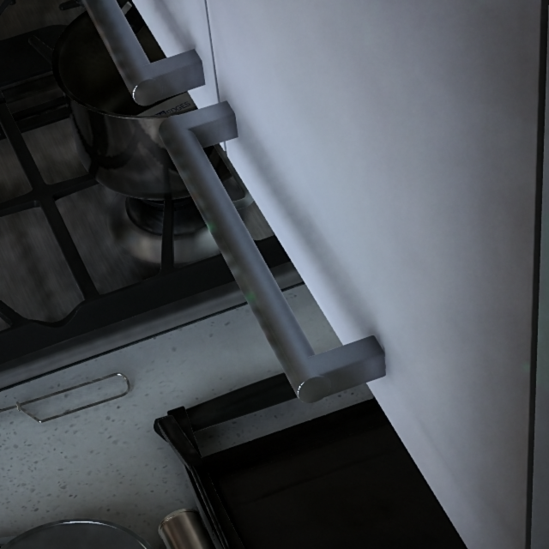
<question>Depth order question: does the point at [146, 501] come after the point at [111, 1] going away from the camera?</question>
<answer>yes</answer>
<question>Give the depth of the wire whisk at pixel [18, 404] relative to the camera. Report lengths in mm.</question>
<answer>1442 mm</answer>
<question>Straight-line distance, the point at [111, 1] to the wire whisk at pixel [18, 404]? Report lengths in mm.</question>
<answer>597 mm</answer>
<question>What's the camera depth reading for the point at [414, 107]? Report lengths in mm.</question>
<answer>597 mm</answer>
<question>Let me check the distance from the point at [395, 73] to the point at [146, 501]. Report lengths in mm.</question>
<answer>821 mm</answer>
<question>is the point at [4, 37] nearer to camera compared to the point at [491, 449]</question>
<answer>no</answer>
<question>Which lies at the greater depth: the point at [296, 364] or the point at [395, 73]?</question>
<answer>the point at [296, 364]</answer>
